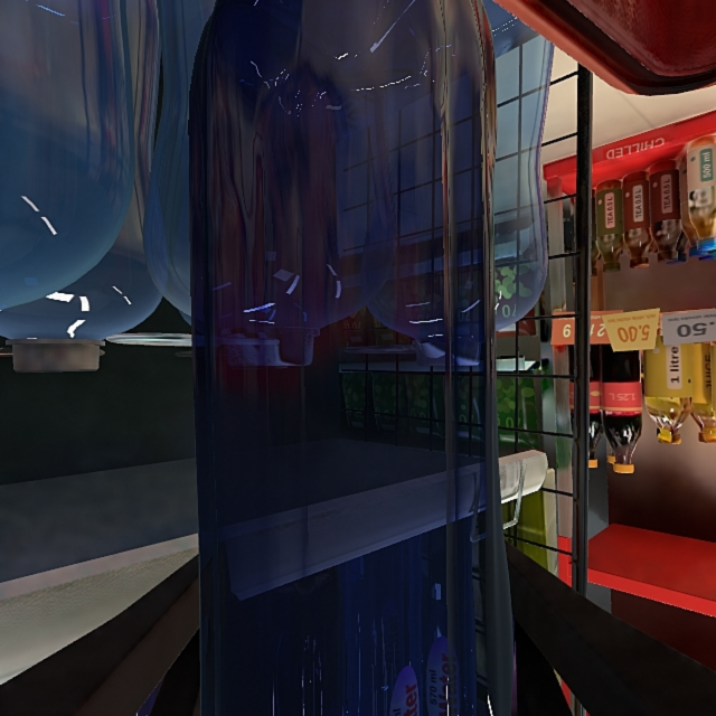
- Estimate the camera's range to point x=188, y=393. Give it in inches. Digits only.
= 19.0
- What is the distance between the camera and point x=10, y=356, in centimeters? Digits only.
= 37.4
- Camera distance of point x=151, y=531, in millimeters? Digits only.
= 262
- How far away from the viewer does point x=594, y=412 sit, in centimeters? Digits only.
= 101.6
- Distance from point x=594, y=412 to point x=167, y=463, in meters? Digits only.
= 0.866
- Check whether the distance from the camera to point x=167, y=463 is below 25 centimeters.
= No
